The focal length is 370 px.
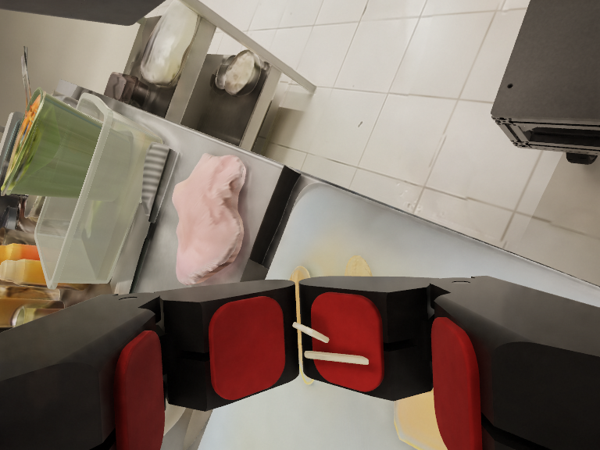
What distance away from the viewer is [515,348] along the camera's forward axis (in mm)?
72

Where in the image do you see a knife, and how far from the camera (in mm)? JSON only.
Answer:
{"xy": [165, 175], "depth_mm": 639}

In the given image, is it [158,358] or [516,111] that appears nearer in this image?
[158,358]

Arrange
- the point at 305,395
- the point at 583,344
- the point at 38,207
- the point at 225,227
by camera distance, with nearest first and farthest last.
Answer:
the point at 583,344 → the point at 305,395 → the point at 225,227 → the point at 38,207

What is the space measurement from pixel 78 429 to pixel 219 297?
0.064 m

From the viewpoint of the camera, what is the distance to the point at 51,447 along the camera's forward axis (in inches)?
2.74

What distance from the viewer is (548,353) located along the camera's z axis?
67mm

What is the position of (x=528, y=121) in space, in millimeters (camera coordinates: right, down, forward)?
(436, -198, 713)

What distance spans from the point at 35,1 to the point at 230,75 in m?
1.648

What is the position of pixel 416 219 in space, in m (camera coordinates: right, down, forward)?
(0.086, -0.004, 0.277)

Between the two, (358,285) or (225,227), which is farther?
(225,227)

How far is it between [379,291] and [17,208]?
3.958ft

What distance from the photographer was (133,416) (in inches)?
3.41

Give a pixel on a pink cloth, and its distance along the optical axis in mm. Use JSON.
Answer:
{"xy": [223, 177], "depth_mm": 483}

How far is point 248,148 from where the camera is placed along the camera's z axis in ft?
5.236

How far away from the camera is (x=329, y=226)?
0.332 meters

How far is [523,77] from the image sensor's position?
2.339ft

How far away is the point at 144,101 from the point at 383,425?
1569 millimetres

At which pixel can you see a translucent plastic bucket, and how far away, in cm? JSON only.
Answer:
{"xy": [72, 149], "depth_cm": 64.4}

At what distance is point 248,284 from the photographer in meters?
0.158
